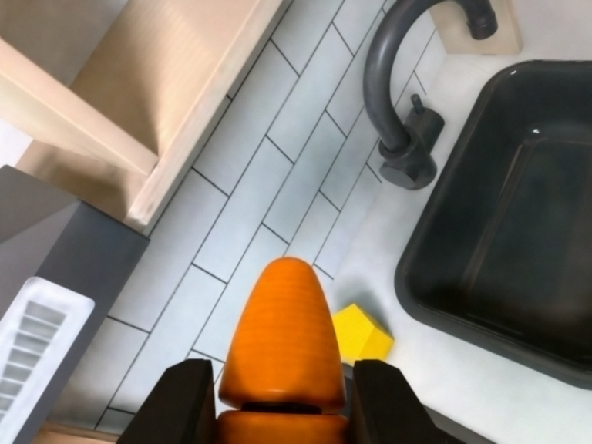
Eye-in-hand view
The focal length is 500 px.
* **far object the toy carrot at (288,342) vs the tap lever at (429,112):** tap lever
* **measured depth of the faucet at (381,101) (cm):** 35.7
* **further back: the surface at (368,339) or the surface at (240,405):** surface at (368,339)
